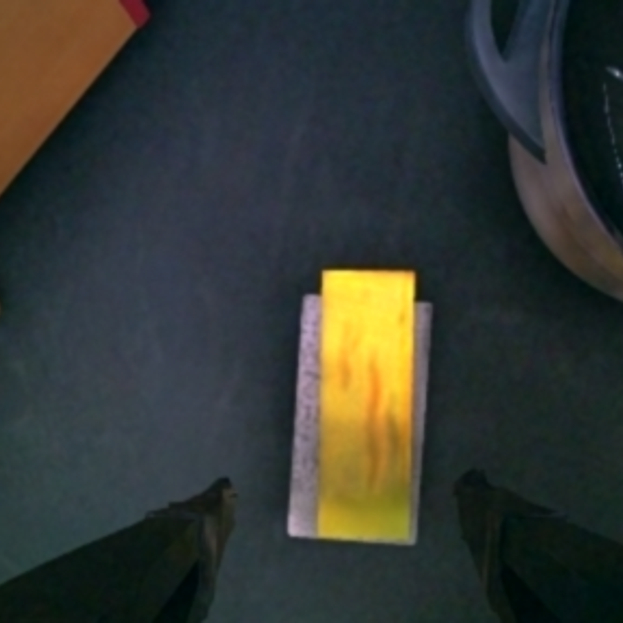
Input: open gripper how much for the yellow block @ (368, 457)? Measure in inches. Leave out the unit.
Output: 1.0
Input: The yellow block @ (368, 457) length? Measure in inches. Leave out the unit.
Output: 2.9
